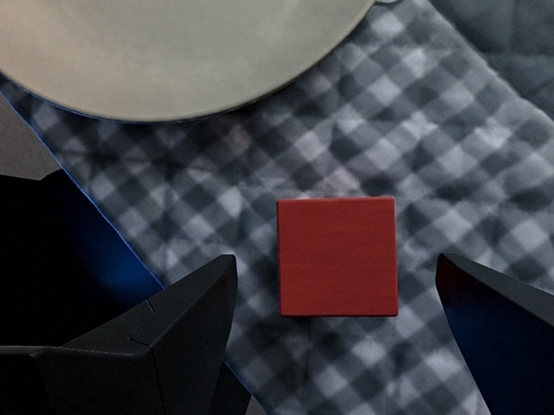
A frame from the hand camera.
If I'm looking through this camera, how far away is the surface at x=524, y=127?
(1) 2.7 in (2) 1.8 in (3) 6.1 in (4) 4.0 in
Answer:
3
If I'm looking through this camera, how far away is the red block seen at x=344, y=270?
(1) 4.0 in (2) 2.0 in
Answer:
1
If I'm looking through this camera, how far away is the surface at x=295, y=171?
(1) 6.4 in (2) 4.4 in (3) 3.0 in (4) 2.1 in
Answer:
1
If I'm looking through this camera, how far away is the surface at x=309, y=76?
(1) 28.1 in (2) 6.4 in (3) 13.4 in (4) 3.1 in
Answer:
2
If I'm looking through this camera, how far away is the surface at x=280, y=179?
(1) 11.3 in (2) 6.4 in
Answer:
2
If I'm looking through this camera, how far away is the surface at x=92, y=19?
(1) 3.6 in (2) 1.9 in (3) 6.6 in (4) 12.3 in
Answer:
3
